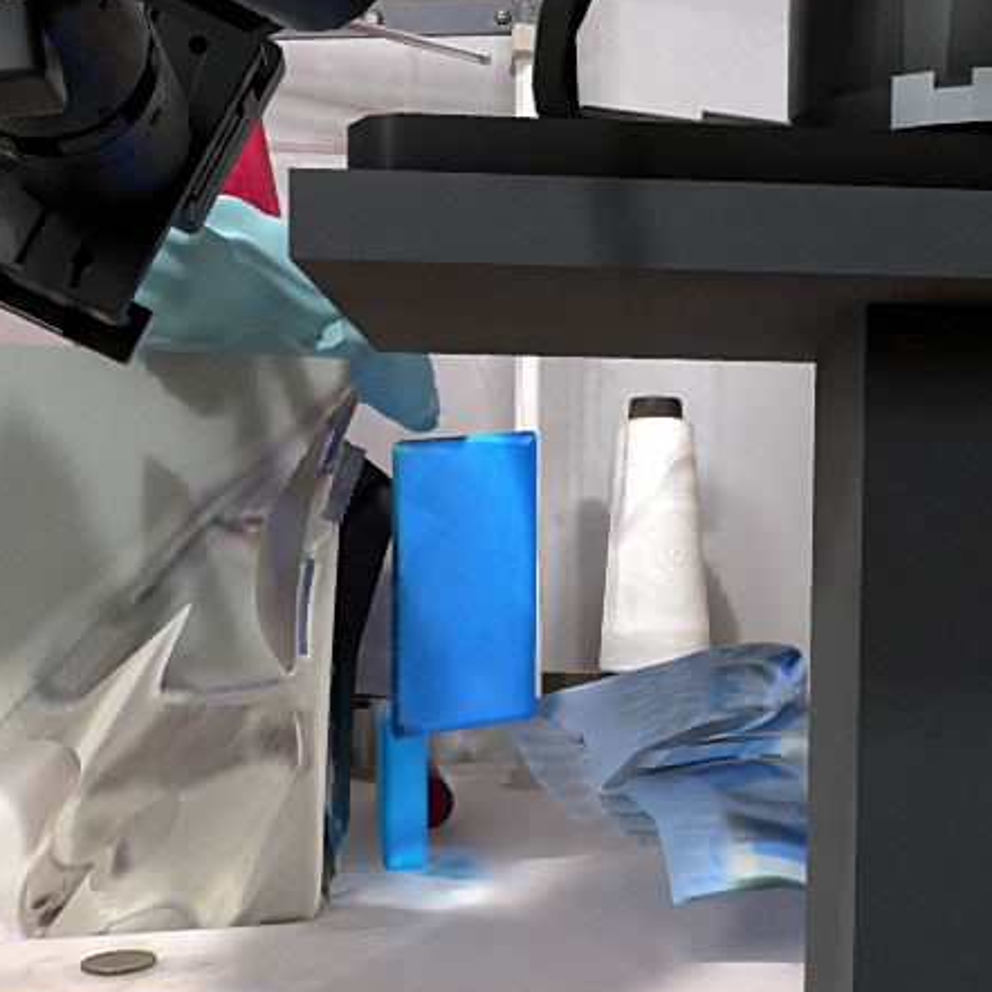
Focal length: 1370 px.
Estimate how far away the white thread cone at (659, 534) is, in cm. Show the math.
True size ~ 5.9 cm
Opposite edges: (610, 534), (702, 534)
Size in the image = 702 - 610 = 92 px
Distance = focal length * true size / size in the image = 1370 * 5.9 / 92 = 87.9 cm
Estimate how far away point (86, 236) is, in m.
0.414
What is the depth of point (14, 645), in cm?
52.5
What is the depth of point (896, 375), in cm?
21.1
